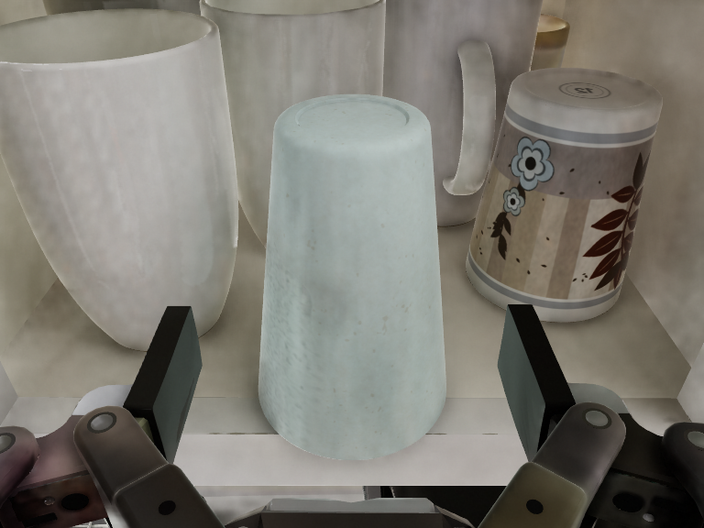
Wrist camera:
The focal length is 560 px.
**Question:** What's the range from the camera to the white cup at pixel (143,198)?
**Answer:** 21.7 centimetres

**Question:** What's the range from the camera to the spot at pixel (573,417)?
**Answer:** 11.4 centimetres

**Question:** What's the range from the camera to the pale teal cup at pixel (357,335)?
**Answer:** 20.1 centimetres

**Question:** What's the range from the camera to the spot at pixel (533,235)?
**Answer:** 28.0 centimetres

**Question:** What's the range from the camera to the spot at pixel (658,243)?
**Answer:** 30.2 centimetres

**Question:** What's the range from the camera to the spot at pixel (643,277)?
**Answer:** 31.7 centimetres

